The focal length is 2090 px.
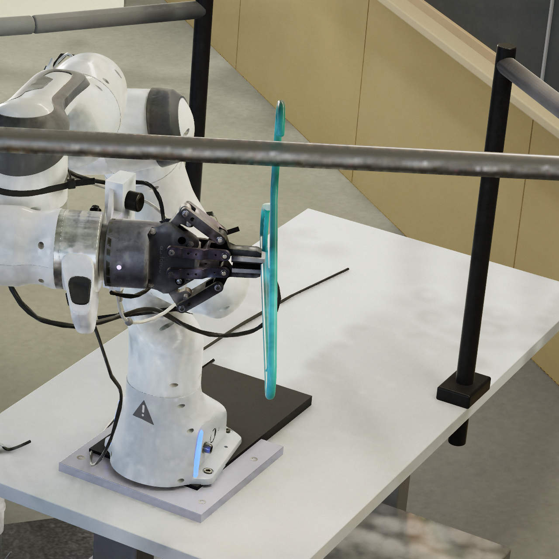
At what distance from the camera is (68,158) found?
252.8 centimetres

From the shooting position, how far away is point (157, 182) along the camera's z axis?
283.5 cm

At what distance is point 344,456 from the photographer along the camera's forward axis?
324.7cm

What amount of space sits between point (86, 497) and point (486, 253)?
76.2cm

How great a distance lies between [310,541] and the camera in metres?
3.018

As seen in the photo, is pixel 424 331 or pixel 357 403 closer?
pixel 357 403

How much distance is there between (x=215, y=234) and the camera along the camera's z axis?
225.3 cm

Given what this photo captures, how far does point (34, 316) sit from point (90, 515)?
431 mm

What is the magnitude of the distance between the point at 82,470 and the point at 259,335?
0.577 metres

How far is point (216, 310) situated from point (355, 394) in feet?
1.872

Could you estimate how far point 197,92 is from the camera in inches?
138.03

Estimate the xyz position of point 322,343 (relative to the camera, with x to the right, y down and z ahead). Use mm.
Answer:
(75, 109, 3591)

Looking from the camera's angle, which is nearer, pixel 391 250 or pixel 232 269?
pixel 232 269

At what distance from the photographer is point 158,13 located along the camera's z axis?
11.173ft

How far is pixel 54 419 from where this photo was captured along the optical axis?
3279 millimetres

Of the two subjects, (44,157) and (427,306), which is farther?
(427,306)

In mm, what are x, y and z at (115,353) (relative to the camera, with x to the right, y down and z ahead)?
(-275, 123, 3497)
